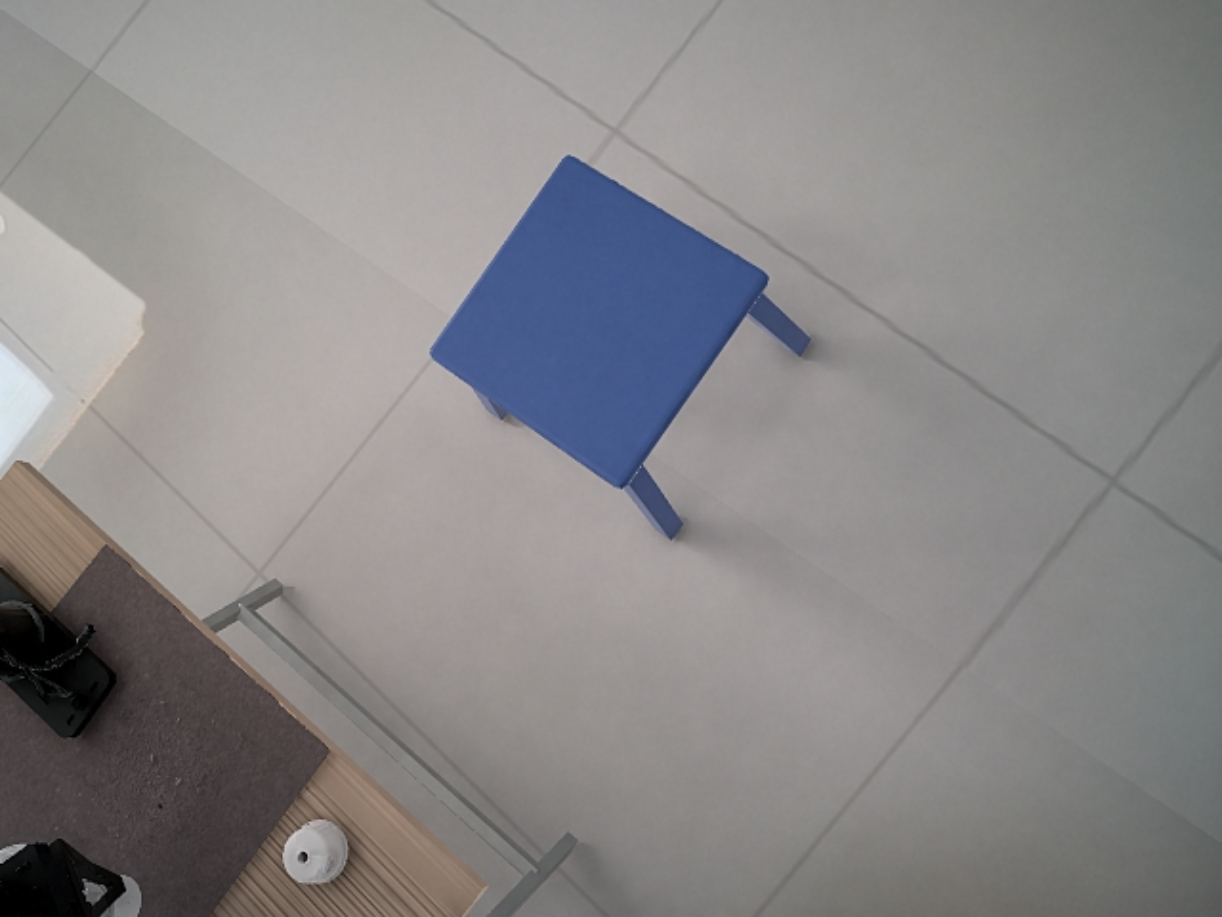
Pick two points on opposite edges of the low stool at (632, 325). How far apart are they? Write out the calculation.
True size ≈ 27.8 cm
Edge pixels: (551, 443), (699, 231)
Apparent size = sqrt((699 - 551)^2 + (443 - 231)^2) = 259 px
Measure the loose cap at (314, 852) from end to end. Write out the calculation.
True size ≈ 5.0 cm
Edge pixels: (282, 852), (347, 852)
Apparent size = 347 - 282 = 65 px
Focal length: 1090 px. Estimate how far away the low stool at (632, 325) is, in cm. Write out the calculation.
Depth = focal length * true size / apparent size = 1090 * 27.8 / 259 = 117.0 cm
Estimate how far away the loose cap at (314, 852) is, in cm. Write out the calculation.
Depth = focal length * true size / apparent size = 1090 * 5.0 / 65 = 83.8 cm
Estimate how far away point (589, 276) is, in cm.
118.9
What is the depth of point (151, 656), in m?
0.954
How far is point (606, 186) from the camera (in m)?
1.202
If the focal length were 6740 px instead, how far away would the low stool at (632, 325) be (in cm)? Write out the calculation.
Depth = focal length * true size / apparent size = 6740 * 27.8 / 259 = 723.4 cm
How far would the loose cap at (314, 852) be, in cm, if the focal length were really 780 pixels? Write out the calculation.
Depth = focal length * true size / apparent size = 780 * 5.0 / 65 = 60.0 cm
